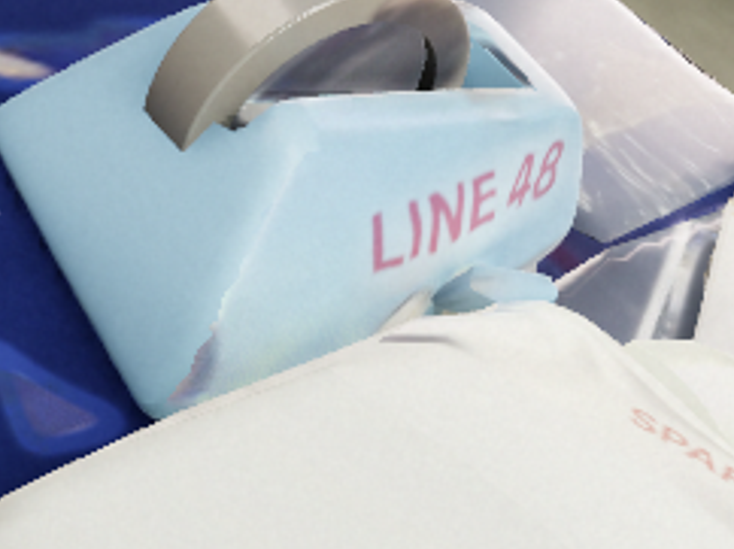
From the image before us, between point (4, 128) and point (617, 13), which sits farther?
point (617, 13)

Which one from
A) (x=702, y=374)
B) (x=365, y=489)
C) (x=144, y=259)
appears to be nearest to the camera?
(x=365, y=489)

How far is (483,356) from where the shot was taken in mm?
400

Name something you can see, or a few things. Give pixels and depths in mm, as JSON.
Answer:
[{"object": "white box", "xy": [732, 326], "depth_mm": 579}]

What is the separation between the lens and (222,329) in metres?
0.44

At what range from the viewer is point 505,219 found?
51.7 cm

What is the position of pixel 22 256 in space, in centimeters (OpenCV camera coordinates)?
(-10.3, -0.5, 48.1)

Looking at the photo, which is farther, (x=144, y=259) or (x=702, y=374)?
(x=144, y=259)

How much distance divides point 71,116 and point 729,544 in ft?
0.78

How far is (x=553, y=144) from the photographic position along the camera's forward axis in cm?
52.0

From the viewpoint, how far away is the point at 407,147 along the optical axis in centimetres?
46.8

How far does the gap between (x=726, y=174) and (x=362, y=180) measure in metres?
0.28

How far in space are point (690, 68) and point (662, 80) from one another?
28 millimetres

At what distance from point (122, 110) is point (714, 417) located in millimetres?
189

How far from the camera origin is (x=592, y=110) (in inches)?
26.87

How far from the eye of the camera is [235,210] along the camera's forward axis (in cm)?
43.9

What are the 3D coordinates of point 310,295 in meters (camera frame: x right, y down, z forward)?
(-0.016, 0.006, 0.459)

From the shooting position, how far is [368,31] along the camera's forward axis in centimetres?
46.4
